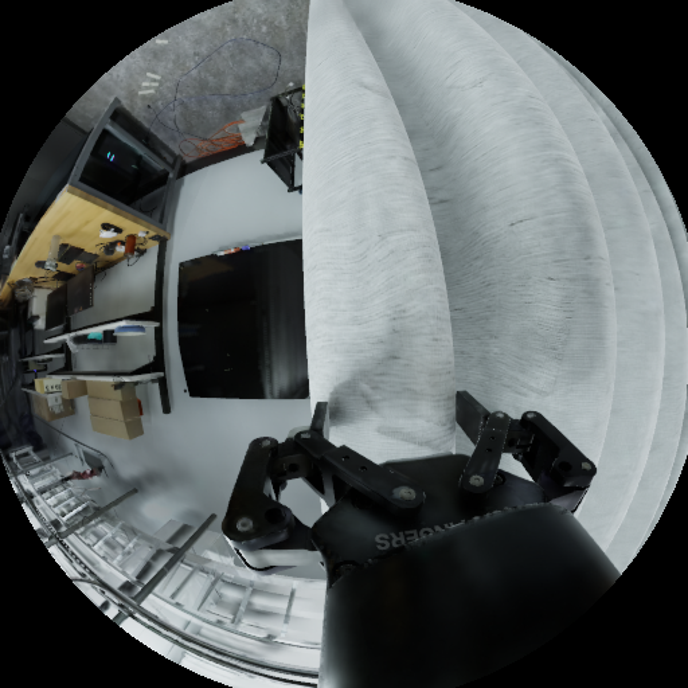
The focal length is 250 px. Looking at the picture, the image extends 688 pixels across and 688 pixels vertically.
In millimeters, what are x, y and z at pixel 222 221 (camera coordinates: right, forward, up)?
(-804, 1371, 812)

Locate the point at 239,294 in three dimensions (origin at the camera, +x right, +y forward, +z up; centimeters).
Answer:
(-60.0, 133.1, 28.3)

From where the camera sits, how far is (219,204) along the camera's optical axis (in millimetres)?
1374

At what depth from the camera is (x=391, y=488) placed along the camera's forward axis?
69 millimetres

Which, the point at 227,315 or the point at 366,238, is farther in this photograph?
the point at 227,315

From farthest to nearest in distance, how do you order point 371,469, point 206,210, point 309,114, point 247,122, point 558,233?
1. point 206,210
2. point 247,122
3. point 309,114
4. point 558,233
5. point 371,469

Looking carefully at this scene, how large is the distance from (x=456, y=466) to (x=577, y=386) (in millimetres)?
117

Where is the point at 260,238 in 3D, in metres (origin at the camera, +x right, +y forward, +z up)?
(-0.504, 1.346, 0.634)

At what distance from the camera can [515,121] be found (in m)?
0.11

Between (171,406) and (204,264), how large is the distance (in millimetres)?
993

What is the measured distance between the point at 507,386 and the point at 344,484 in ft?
0.49

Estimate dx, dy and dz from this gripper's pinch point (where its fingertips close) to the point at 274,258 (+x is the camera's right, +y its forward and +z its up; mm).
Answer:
(-420, 1134, 519)

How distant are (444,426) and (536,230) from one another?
0.15 meters

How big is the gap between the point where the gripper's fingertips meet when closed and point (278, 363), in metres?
1.21

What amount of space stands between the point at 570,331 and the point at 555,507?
5.51 inches

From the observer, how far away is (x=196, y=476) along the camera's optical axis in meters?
1.40

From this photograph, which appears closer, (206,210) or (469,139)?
(469,139)

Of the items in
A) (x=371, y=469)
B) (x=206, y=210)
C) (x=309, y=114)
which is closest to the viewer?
(x=371, y=469)

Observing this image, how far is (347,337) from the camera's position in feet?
0.47

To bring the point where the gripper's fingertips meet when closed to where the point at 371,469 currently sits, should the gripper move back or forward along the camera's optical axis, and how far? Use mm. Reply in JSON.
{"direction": "back", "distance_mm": 89}

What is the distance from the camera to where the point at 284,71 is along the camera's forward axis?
0.78 meters

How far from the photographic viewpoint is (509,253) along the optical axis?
0.496 feet

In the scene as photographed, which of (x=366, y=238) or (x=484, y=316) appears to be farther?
(x=484, y=316)

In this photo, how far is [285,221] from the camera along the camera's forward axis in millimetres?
1331

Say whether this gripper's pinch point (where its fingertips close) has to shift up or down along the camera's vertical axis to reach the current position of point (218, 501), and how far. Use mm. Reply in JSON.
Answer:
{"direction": "down", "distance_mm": 1105}

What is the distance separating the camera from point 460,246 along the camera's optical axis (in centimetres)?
20.2

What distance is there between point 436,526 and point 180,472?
2.04 meters
